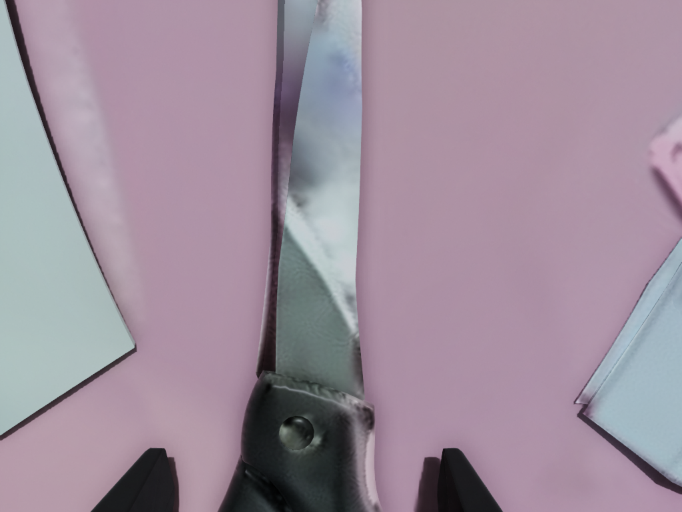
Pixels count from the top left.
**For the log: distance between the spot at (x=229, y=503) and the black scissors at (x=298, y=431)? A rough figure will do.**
Around 1 in, point to point.

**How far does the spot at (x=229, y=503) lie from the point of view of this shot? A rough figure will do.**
It's 5 in away.

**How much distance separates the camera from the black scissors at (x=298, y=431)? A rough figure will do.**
Looks like 5 in.

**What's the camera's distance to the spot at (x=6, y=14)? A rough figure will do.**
Estimated at 4 in.

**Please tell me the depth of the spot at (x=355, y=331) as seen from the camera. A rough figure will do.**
That's 5 in.

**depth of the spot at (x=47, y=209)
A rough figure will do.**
Approximately 5 in.

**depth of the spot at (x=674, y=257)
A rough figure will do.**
5 in from the camera.

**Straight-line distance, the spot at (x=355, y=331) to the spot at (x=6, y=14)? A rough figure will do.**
Roughly 3 in in a straight line.

